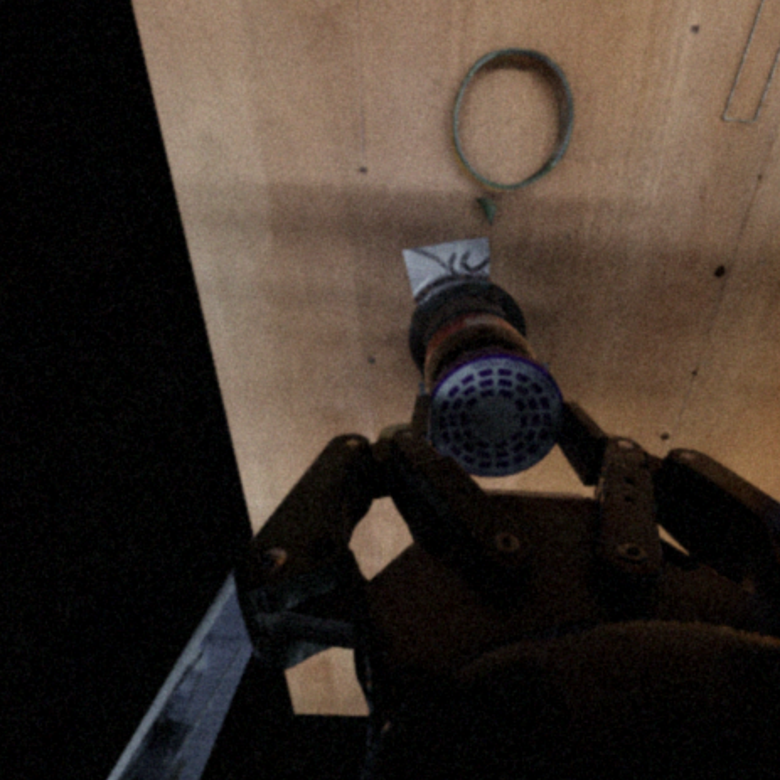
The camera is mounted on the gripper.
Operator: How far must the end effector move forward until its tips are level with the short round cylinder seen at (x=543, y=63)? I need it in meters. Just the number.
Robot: 0.120
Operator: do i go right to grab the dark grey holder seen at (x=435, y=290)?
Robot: Nope
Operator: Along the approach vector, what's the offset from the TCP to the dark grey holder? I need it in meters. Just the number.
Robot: 0.135
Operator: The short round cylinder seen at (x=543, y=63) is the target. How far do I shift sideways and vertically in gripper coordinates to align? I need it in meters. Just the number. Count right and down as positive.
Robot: +0.039, -0.191
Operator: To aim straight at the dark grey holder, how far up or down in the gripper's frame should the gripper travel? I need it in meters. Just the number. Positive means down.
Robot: -0.047
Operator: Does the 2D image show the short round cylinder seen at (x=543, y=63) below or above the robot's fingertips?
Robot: Above
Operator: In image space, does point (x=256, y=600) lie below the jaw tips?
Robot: Yep
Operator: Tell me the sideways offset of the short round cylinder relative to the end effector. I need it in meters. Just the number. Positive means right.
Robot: +0.039
